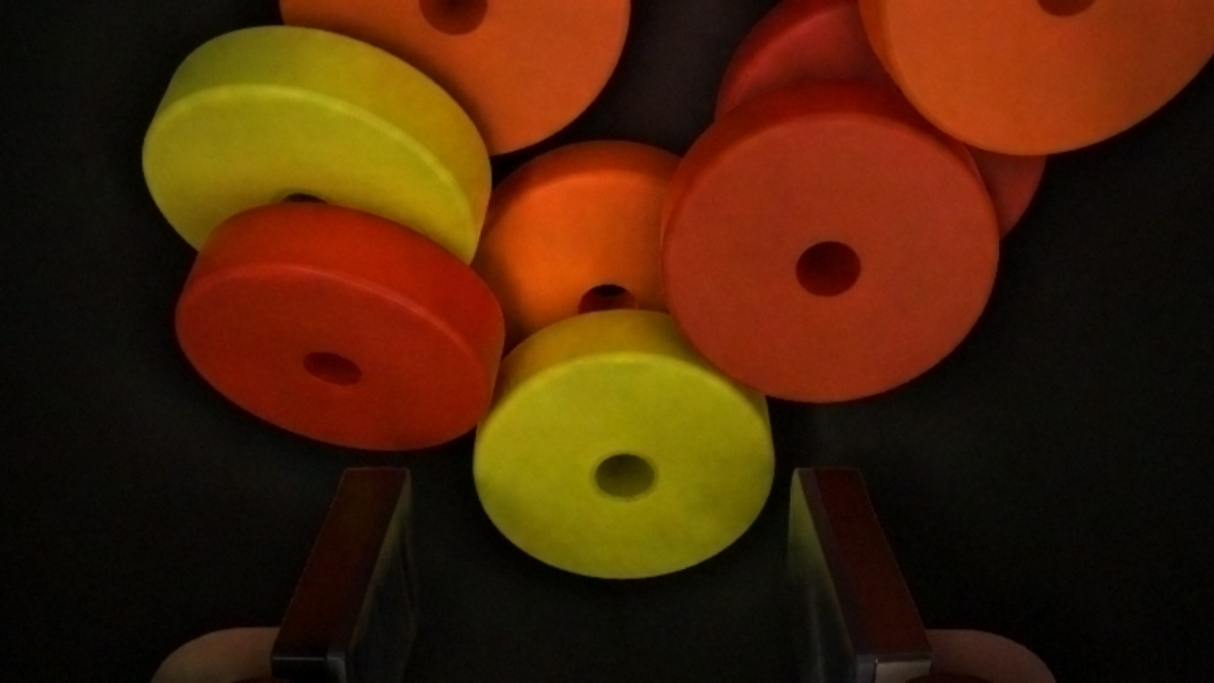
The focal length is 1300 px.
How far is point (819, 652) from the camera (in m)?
0.133
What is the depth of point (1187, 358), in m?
0.149
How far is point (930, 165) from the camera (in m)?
0.133
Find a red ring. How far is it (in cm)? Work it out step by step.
Location: (852, 150)
Edges: (660, 241), (998, 241)
Size in the image = 998 - 660 = 338 px
True size: about 3.6 cm
Depth = focal length * true size / size in the image = 1300 * 3.6 / 338 = 13.8 cm
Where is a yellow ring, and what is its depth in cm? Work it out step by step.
Location: (580, 418)
Edges: (474, 444), (772, 444)
Size in the image = 772 - 474 = 298 px
True size: about 3.5 cm
Depth = focal length * true size / size in the image = 1300 * 3.5 / 298 = 15.3 cm
